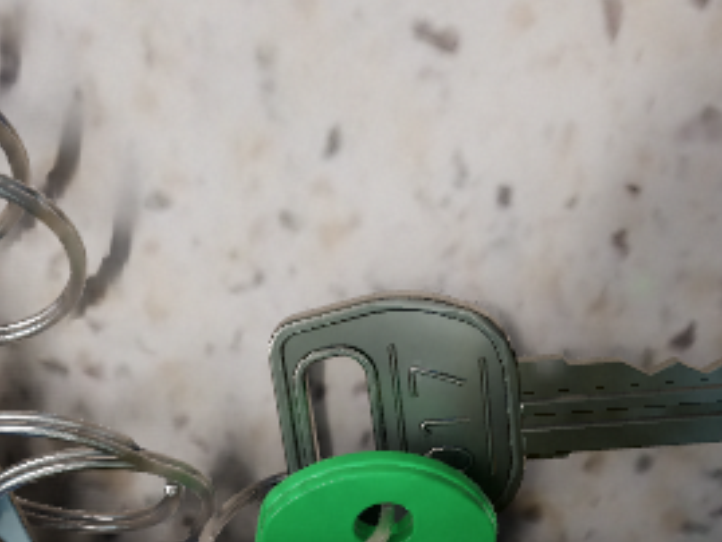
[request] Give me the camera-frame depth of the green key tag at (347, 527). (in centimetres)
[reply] about 7.8 centimetres
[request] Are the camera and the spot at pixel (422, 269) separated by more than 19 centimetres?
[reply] no
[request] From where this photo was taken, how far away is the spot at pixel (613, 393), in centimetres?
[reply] about 8.1 centimetres
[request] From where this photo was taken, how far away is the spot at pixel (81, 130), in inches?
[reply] about 3.1 inches
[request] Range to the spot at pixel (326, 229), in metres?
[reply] about 0.080 metres
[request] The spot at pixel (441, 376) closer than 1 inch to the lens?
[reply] no
